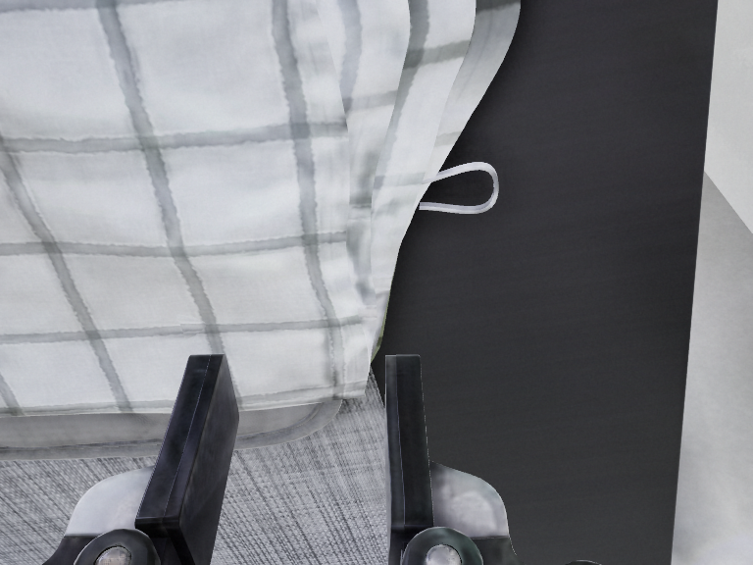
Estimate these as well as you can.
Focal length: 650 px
Operator: Where does the spot at pixel (577, 543) sit laterally compared with the fingertips (m)? Answer in JSON. Use signs: + is left.
Robot: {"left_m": -0.12}
Operator: What side-to-side motion aligns the claw with the spot at pixel (235, 134) (m)? Answer in JSON. Count left as positive.
Robot: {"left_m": 0.02}
Operator: How far forward, along the gripper's axis, is the spot at pixel (336, 178) from the tips of the jaws (m)? Answer in JSON.
Robot: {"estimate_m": 0.06}
Operator: Moving forward 0.03 m along where it's aimed, does the hand stay short of the spot at pixel (235, 134)? Answer in JSON.
Robot: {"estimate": true}
